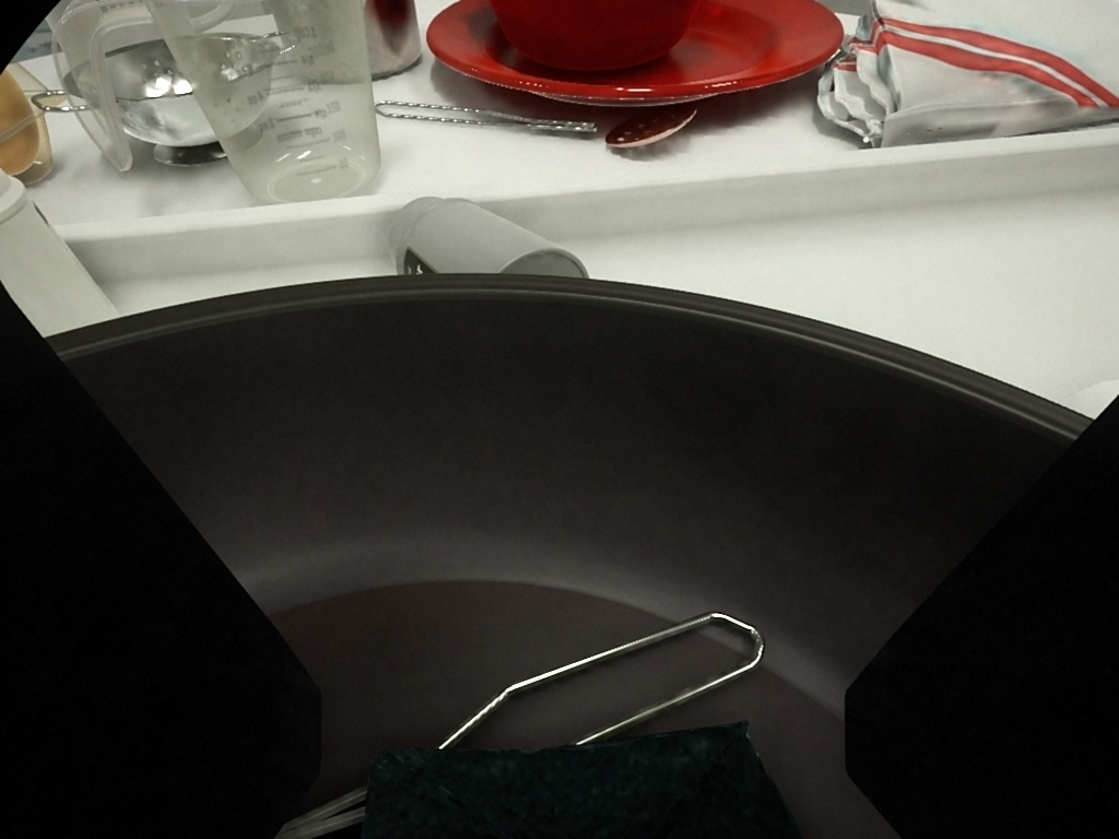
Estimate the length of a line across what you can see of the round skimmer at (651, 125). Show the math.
Physical size ~ 4.7 cm
Opposite edges: (607, 143), (695, 108)
Size in pixels = sqrt((695 - 607)**2 + (143 - 108)**2) = 95 px
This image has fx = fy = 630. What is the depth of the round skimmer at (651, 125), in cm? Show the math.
Distance from the camera = focal length * physical size / size in pixels = 630 * 4.7 / 95 = 31.2 cm
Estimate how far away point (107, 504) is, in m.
0.050
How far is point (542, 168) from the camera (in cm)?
31.4
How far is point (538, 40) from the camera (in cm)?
38.0
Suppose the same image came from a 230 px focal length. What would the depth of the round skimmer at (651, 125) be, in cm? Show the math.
Distance from the camera = focal length * physical size / size in pixels = 230 * 4.7 / 95 = 11.4 cm
